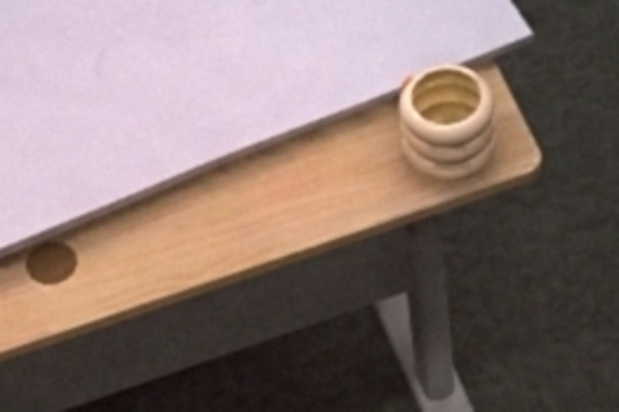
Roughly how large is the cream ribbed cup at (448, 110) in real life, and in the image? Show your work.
Physical size: about 12.9 cm
Edges: (448, 63), (448, 180)
Size in the image = 180 - 63 = 117 px
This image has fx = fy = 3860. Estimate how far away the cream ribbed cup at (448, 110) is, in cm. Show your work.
Distance = focal length * physical size / size in the image = 3860 * 12.9 / 117 = 425.6 cm
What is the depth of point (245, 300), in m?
4.529
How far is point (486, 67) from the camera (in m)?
4.359
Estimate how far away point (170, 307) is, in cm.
449.0
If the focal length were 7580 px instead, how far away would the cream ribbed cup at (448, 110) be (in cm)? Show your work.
Distance = focal length * physical size / size in the image = 7580 * 12.9 / 117 = 835.7 cm
